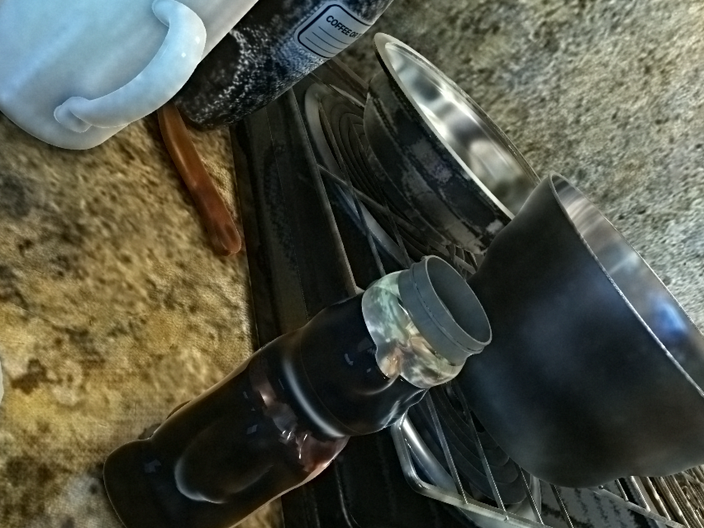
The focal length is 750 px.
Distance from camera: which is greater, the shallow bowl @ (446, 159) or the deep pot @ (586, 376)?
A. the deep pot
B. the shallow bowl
B.

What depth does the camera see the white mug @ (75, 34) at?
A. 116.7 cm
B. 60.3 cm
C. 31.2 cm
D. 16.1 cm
C.

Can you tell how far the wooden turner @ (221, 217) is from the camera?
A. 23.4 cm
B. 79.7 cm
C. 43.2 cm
C.

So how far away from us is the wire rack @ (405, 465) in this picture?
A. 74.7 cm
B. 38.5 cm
B.

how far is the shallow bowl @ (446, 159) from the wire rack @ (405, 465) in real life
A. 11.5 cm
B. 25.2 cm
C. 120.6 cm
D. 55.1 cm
B.

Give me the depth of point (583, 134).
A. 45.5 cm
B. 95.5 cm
B.

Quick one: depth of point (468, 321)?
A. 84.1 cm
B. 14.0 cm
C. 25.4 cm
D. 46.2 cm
C.

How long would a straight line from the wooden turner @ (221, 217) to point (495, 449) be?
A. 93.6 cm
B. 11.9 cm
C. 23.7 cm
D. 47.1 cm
C.

